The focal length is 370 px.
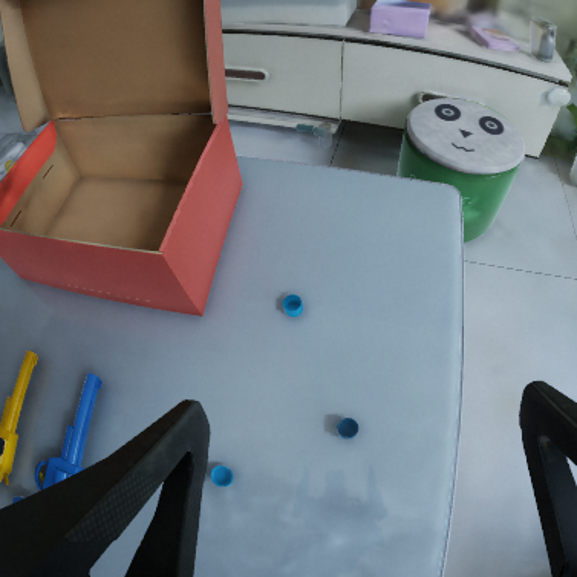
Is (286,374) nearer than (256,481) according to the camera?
No

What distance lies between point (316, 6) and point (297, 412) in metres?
0.94

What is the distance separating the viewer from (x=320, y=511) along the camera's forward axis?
28.7 cm

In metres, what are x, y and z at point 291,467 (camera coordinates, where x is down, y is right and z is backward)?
(0.163, -0.003, -0.310)

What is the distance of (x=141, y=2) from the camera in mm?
292

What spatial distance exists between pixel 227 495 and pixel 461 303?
0.31 metres

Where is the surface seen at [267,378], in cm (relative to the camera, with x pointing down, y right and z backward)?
(8.8, -2.2, -35.5)

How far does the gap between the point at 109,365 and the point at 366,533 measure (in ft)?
0.98

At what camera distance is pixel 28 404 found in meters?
0.35

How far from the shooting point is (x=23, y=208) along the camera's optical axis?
0.42 meters

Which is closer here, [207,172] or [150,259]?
[150,259]

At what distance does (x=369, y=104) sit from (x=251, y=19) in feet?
1.42

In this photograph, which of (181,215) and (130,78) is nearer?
(181,215)

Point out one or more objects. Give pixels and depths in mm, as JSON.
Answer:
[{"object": "cabinet drawer", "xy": [387, 84], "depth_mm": 875}, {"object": "blue toy gun", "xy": [71, 459], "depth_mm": 300}, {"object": "red cardboard box", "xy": [155, 215], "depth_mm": 472}]

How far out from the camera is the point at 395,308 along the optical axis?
37.8 cm

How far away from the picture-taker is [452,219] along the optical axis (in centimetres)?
42.9

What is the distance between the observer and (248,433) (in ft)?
1.08

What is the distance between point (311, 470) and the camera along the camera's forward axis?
307 mm
